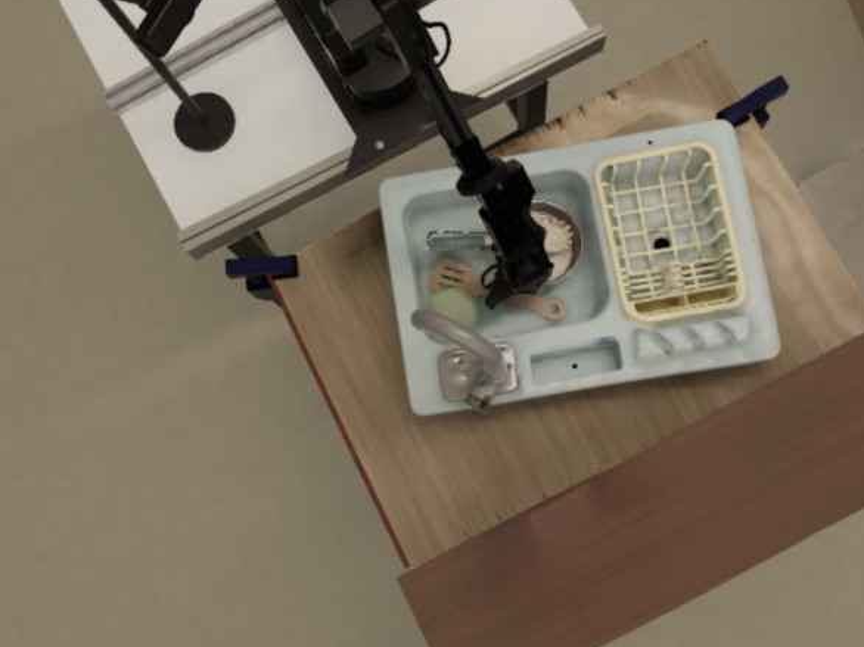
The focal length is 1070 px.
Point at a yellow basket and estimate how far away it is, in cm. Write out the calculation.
Pixel: (709, 294)
Edge pixels: (651, 149), (687, 316)
Apparent size = √((687 − 651)² + (316 − 149)²) = 171 px
True size ≈ 18.7 cm
Depth = focal length × true size ÷ apparent size = 1070 × 18.7 ÷ 171 = 117.0 cm
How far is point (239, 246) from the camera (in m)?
1.564
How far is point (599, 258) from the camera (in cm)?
117.1
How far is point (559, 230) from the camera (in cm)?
120.8
